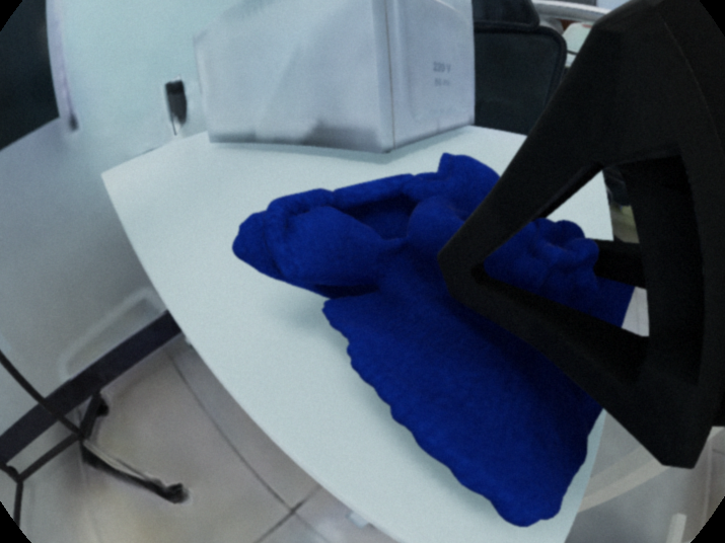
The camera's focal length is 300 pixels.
What's the distance to the white box at (337,41) from the camera position, in centimeters?
=> approx. 24.4cm
How far is the spot at (437,192) from me, looking through this camera, in centimeters?
=> approx. 11.4cm
From the camera, how far is the spot at (341,231), in centimeters?
=> approx. 9.6cm
How much distance separates the camera from the spot at (266,104), in centimeters?
=> approx. 36.3cm
From the camera's point of view, is the spot at (270,64) or the spot at (610,178) farther away?
=> the spot at (610,178)
